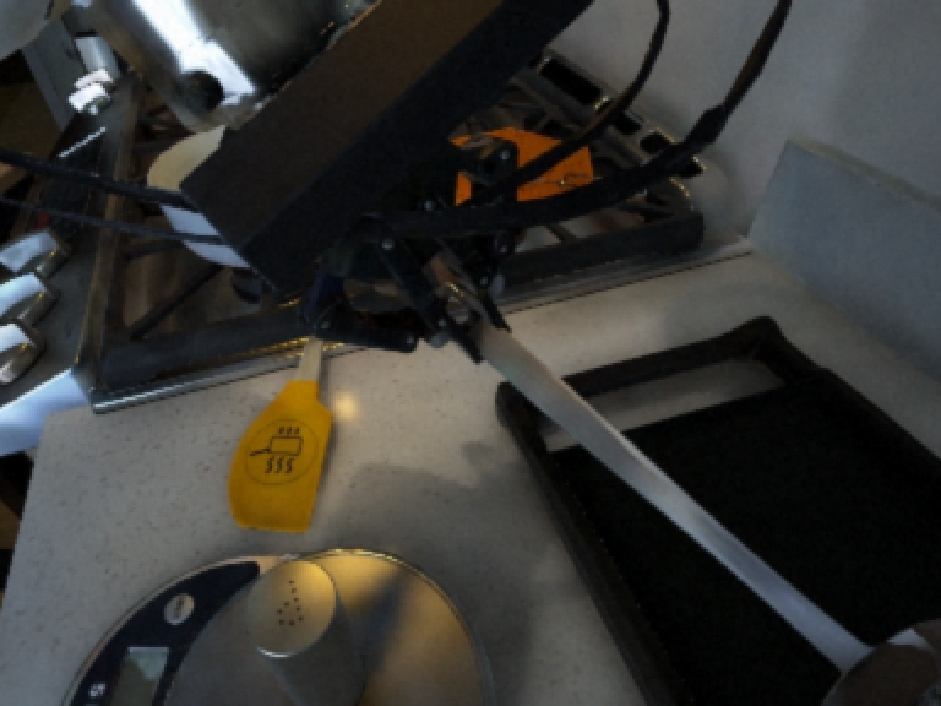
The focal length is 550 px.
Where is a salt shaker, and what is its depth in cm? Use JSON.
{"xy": [307, 648], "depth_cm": 17.7}
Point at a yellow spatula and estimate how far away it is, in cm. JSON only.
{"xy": [256, 491], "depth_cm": 35.6}
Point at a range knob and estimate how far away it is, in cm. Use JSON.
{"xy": [15, 341], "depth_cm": 42.5}
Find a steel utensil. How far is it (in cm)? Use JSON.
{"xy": [937, 672], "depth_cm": 19.7}
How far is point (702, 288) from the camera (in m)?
0.494
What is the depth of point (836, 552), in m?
0.294
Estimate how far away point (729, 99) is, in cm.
16.9
